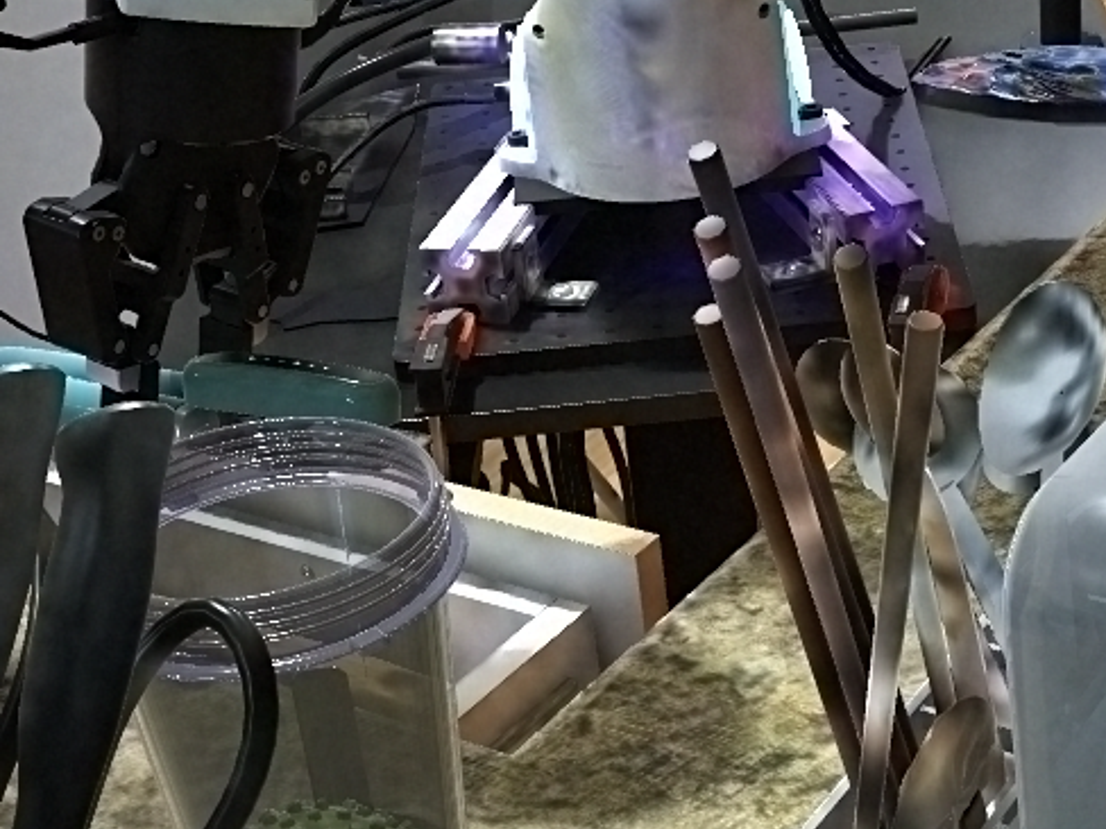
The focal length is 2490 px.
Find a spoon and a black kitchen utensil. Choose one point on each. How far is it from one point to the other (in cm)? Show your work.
Spoon: at (930, 798), depth ≈ 56.8 cm
Black kitchen utensil: at (73, 712), depth ≈ 48.5 cm
Offset in the image plane ≈ 17.0 cm
Depth offset = 56.8 - 48.5 = 8.3 cm
Straight-line distance = √(offset in the image plane² + depth offset²) = √(17.0² + 8.3²) = 18.9 cm
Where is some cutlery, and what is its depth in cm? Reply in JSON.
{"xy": [1059, 327], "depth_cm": 56.4}
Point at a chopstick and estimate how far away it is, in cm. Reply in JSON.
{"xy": [919, 395], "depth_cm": 47.3}
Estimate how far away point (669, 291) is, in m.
1.361
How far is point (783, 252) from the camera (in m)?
1.394
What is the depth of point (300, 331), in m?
1.373
